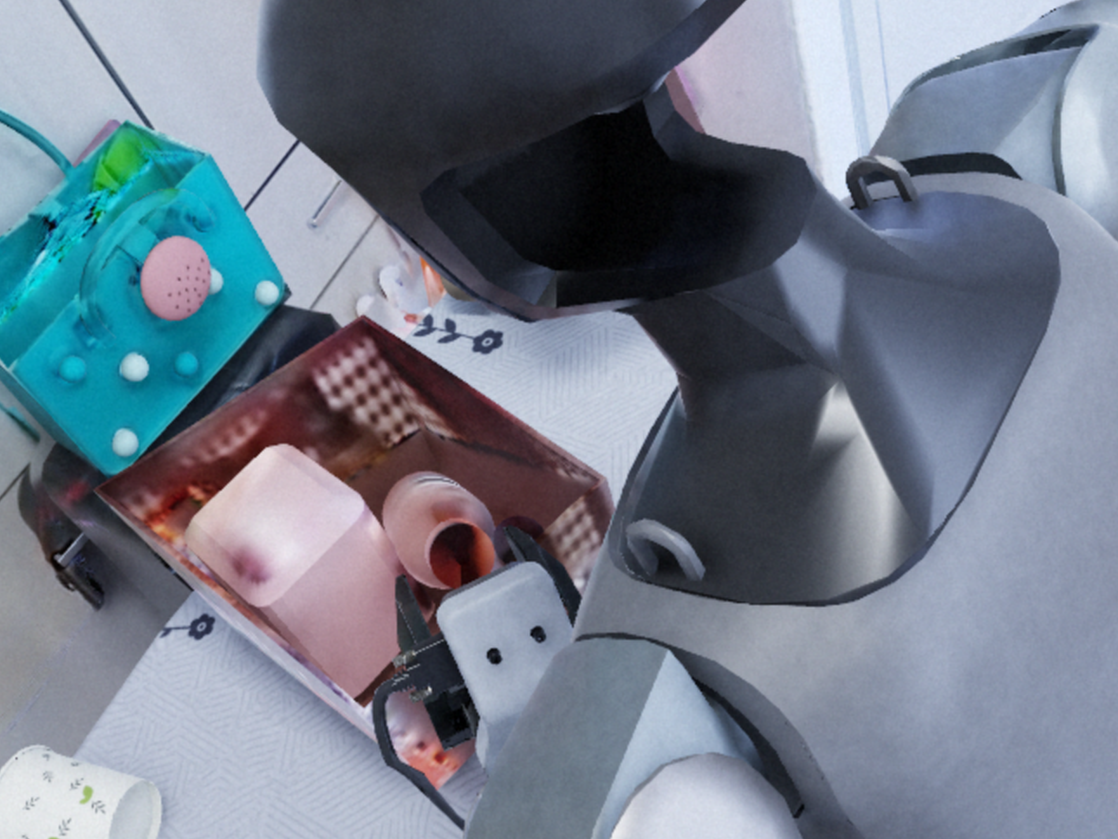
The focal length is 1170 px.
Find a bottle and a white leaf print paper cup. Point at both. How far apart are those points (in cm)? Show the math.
Bottle: at (451, 553), depth ≈ 59.7 cm
White leaf print paper cup: at (66, 798), depth ≈ 67.6 cm
Gap across the image ≈ 26.9 cm
Depth gap = 67.6 − 59.7 = 7.9 cm
Distance = √(gap across the image² + depth gap²) = √(26.9² + 7.9²) = 28.0 cm
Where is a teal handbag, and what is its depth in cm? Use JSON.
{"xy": [71, 273], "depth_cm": 125.1}
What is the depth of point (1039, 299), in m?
0.313
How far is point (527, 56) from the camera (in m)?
0.221
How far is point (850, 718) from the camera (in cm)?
28.5
